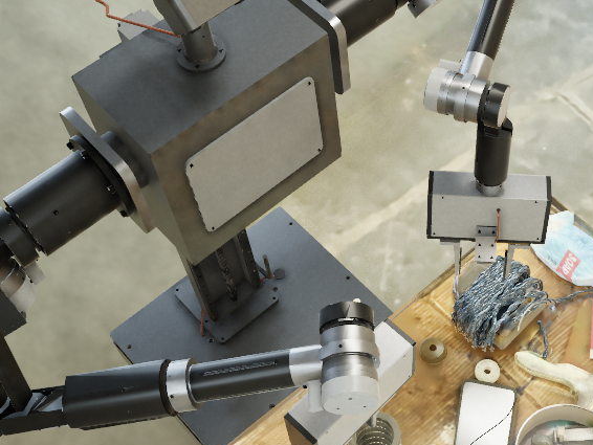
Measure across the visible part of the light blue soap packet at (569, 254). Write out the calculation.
True span ≈ 8.3 cm
Edge pixels: (552, 269), (592, 237)
Span in pixels = √((592 − 552)² + (269 − 237)²) = 51 px
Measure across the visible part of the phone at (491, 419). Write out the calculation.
True span ≈ 7.8 cm
Edge pixels: (457, 414), (512, 422)
Span in pixels = √((512 − 457)² + (422 − 414)²) = 56 px
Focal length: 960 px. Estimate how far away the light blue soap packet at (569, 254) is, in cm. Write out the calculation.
Distance from the camera = focal length × true span / span in pixels = 960 × 8.3 / 51 = 156.2 cm
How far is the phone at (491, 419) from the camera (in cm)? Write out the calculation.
Distance from the camera = focal length × true span / span in pixels = 960 × 7.8 / 56 = 133.7 cm
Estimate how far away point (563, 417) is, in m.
1.357
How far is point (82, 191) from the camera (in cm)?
124.5
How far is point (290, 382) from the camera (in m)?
0.853
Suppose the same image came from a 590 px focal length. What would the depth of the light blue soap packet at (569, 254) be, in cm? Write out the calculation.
Distance from the camera = focal length × true span / span in pixels = 590 × 8.3 / 51 = 96.0 cm
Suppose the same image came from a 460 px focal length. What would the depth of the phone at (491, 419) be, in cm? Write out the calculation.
Distance from the camera = focal length × true span / span in pixels = 460 × 7.8 / 56 = 64.1 cm
